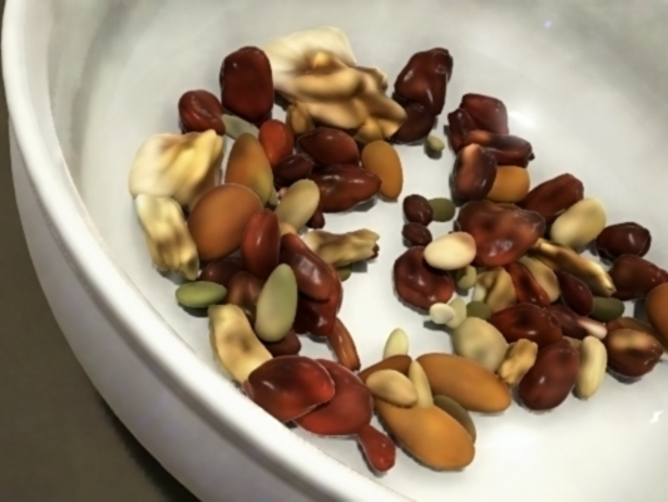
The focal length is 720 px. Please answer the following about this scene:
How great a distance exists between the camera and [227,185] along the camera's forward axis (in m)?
0.148

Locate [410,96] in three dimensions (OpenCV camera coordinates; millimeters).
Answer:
(20, -40, 186)

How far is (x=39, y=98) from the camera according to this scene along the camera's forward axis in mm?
92

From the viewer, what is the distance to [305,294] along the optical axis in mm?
148

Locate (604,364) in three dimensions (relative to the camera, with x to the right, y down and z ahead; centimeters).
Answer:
(5.8, 2.4, 15.3)

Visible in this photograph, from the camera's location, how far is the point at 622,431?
0.485 ft

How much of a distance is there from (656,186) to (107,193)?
13.4cm

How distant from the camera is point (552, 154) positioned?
19.5 centimetres

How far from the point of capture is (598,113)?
0.193 m

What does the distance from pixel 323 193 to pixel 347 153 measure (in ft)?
0.037

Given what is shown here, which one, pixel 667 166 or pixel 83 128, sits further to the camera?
pixel 667 166

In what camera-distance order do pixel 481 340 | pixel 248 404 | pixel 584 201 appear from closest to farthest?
pixel 248 404 < pixel 481 340 < pixel 584 201

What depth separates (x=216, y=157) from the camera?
151mm

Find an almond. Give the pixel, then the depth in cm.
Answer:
(439, 433), 13.2 cm

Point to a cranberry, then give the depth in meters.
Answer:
[321,143], 0.169 meters

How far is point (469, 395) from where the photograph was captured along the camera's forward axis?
14.6 centimetres

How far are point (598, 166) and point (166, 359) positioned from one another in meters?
0.150

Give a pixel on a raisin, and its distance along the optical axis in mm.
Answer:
(425, 286), 160 mm

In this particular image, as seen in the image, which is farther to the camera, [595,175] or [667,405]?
[595,175]

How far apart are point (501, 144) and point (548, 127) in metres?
0.021
